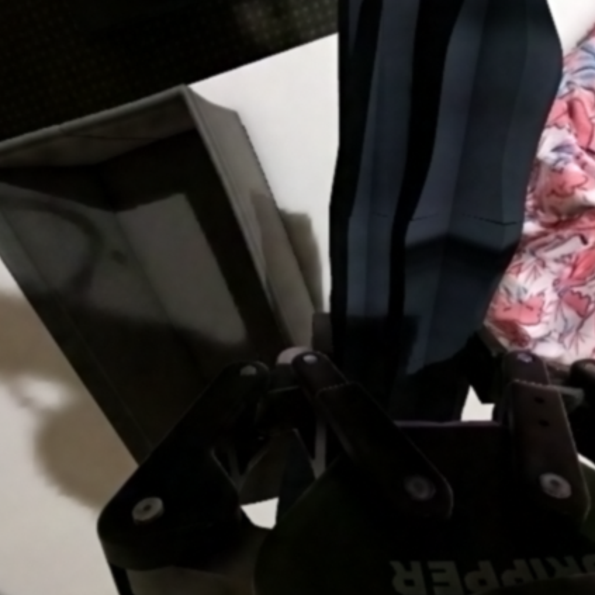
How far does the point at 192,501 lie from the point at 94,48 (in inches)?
50.47

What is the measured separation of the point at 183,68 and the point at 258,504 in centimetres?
105.1

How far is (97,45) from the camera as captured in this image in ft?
3.452

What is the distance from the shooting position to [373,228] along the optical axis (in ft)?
0.414

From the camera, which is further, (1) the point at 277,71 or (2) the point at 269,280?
(1) the point at 277,71

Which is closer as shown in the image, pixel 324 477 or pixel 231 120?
pixel 324 477

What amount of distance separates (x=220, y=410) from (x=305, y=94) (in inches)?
11.77

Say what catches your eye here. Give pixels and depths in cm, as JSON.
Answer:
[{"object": "dark blue cloth", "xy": [415, 154], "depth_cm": 11.2}]

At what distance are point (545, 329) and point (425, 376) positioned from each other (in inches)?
8.40

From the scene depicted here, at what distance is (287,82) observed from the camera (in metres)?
0.320

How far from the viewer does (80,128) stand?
0.224m

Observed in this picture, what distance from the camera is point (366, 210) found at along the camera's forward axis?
0.124 meters

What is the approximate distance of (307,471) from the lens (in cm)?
18.5

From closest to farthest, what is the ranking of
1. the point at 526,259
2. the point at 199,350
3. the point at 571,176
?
1. the point at 571,176
2. the point at 526,259
3. the point at 199,350

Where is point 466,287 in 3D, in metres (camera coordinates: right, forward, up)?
(0.061, 0.129, 0.003)

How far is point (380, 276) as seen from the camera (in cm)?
13.2

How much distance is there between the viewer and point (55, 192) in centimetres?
30.7

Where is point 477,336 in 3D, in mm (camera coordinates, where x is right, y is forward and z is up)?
(68, 134, -15)
